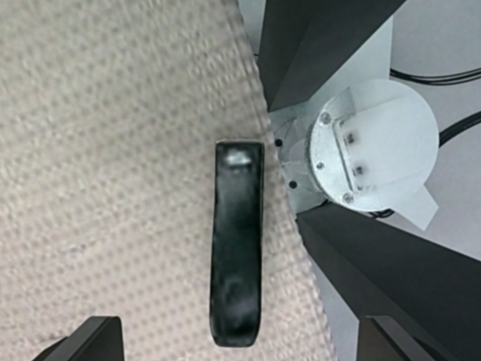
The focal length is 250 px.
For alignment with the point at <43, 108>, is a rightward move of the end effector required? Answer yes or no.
no
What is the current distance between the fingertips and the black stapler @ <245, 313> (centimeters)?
Estimated at 6.0 cm.
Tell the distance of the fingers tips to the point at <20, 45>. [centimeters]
21.3 cm away.
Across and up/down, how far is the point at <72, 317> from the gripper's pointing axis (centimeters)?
You'd move 12.5 cm to the left and 5.8 cm down.
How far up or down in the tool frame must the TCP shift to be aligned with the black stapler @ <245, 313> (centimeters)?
The gripper should go 2.4 cm down.
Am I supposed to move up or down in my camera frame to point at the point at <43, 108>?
Looks like up.
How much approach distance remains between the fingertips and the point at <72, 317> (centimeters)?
Roughly 10.4 cm ahead of the tips.
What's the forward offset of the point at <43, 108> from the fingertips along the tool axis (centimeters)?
10.3 cm more.
